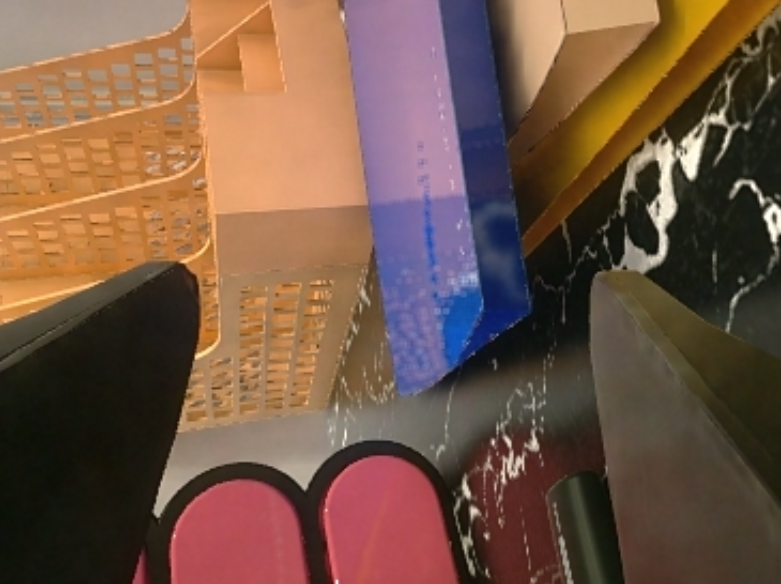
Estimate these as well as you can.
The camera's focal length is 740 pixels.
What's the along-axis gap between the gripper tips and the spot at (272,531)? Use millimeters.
164 millimeters.

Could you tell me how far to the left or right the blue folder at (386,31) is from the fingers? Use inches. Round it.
Left by 1 inch.

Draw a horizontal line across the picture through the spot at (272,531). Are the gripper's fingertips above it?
Yes.

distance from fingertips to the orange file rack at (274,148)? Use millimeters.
321 millimeters.

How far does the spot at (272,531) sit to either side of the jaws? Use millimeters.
Left by 71 millimeters.

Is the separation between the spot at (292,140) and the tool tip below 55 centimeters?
Yes.

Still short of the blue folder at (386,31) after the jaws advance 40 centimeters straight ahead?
No.

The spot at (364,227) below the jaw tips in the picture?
No.

